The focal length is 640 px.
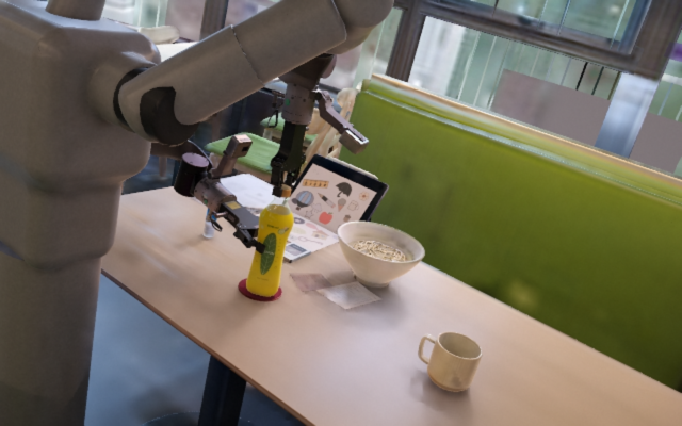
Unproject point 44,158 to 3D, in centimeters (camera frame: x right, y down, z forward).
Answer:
(-40.4, -7.5, 86.5)

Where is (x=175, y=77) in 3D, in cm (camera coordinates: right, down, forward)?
(-20.8, -17.0, 79.7)

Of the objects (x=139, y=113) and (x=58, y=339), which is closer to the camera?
(x=139, y=113)

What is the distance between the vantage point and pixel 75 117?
86.1 centimetres

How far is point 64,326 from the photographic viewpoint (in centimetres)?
105.4

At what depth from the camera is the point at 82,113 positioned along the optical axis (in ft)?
2.84

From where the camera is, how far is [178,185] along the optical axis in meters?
1.37

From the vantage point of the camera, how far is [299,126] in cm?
118.0

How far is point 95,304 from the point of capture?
1112mm

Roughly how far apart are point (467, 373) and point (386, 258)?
0.40 meters

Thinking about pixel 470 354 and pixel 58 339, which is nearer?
pixel 58 339

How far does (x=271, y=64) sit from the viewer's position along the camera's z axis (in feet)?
2.64

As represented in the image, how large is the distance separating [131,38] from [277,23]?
24.8cm

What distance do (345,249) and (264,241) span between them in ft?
0.73

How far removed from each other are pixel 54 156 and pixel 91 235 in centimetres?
18.5

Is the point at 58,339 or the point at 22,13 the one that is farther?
the point at 58,339

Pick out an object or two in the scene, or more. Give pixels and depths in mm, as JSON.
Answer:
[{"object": "white paper slip", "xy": [353, 292], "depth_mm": 1403}, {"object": "white bowl", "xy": [393, 249], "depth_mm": 1514}, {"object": "mug", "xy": [452, 371], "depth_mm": 1123}, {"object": "black stand", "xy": [369, 179], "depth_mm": 1725}, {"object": "pink paper slip", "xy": [310, 279], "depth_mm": 1412}, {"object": "yellow drink bottle", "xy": [274, 234], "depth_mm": 1237}]

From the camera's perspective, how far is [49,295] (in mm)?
1016
